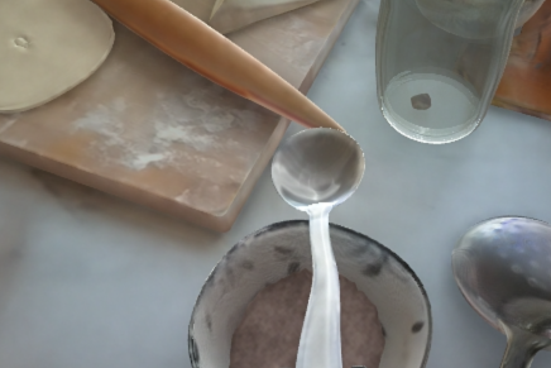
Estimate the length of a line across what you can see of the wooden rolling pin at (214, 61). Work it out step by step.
Real size ≈ 2.9 cm
Endpoints: (205, 77), (229, 40)
Apparent size = √((229 - 205)² + (77 - 40)²) = 44 px
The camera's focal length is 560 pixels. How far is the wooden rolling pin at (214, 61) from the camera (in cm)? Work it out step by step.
Distance from the camera = focal length · real size / apparent size = 560 · 2.9 / 44 = 36.9 cm
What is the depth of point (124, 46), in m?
0.41
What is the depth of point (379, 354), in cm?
29.9
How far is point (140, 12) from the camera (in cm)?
38.6
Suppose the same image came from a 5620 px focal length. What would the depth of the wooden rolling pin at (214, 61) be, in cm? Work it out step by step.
Distance from the camera = focal length · real size / apparent size = 5620 · 2.9 / 44 = 370.4 cm
